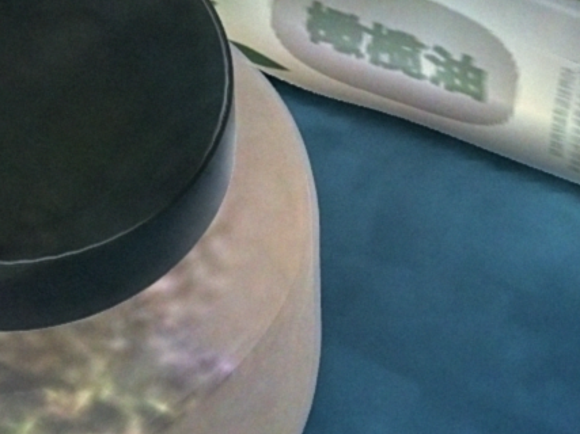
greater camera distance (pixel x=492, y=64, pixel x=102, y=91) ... Pixel x=492, y=64.
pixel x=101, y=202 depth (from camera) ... 41.5 cm.
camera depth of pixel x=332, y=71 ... 52.1 cm.
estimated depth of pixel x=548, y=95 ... 50.0 cm.
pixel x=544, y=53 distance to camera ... 49.3 cm.
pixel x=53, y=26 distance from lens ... 43.2 cm.
